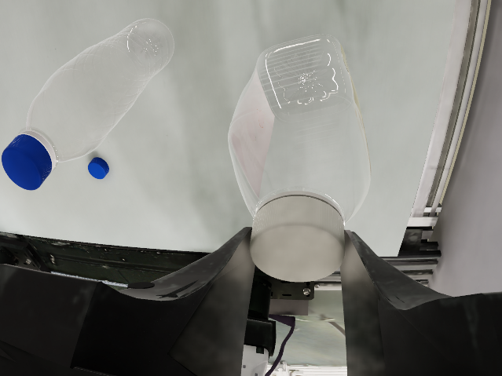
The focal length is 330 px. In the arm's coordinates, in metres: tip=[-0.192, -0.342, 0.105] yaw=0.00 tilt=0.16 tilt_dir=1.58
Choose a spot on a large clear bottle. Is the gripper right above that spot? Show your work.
Large clear bottle: at (319, 146)
Spot straight below the gripper: (306, 74)
Offset right in the image: about 0.009 m
Offset up in the image: about 0.024 m (as if seen from straight overhead; perspective puts the point's pixel below the landing spot)
Image right, in the arm's axes = (cos(yaw), sin(yaw)) = (cos(0.00), sin(0.00)) = (1.000, 0.000)
Image up, in the arm's axes = (-sin(yaw), cos(yaw)) = (0.000, 1.000)
Move = offset right * image right + offset up * image up = 0.009 * (1.000, 0.000) + 0.024 * (0.000, 1.000) = (0.009, 0.024) m
Goal = tip + move = (-0.192, -0.342) + (0.009, 0.024) = (-0.183, -0.318) m
Distance to move = sqrt(0.009^2 + 0.024^2) = 0.026 m
Lined up (within 0.02 m)? 0.026 >= 0.02, so no
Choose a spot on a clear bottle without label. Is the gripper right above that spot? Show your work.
Clear bottle without label: at (94, 89)
Spot straight below the gripper: (306, 74)
Offset right in the image: about -0.128 m
Offset up in the image: about 0.045 m (as if seen from straight overhead; perspective puts the point's pixel below the landing spot)
Image right, in the arm's axes = (cos(yaw), sin(yaw)) = (cos(0.00), sin(0.00)) = (1.000, 0.000)
Image up, in the arm's axes = (-sin(yaw), cos(yaw)) = (0.000, 1.000)
Move = offset right * image right + offset up * image up = -0.128 * (1.000, 0.000) + 0.045 * (0.000, 1.000) = (-0.128, 0.045) m
Goal = tip + move = (-0.192, -0.342) + (-0.128, 0.045) = (-0.320, -0.297) m
Distance to move = sqrt((-0.128)^2 + 0.045^2) = 0.136 m
Lined up (within 0.02 m)? 0.136 >= 0.02, so no
